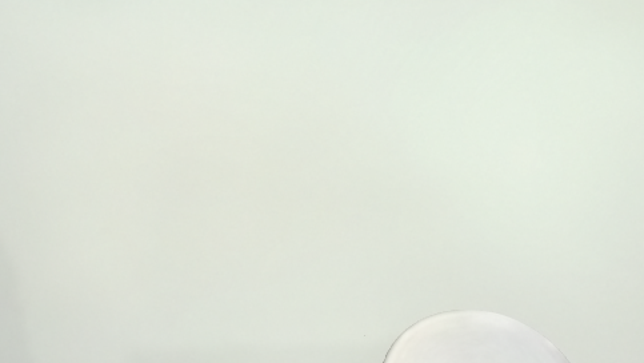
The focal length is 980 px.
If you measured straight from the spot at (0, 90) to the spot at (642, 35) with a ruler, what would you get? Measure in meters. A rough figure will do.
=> 0.27 m
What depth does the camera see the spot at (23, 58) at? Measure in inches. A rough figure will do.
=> 16 in
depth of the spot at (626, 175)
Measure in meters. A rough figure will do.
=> 0.37 m
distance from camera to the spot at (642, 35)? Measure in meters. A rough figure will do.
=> 0.43 m
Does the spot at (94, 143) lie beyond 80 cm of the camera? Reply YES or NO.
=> NO
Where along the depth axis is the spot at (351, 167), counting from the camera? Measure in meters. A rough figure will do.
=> 0.37 m
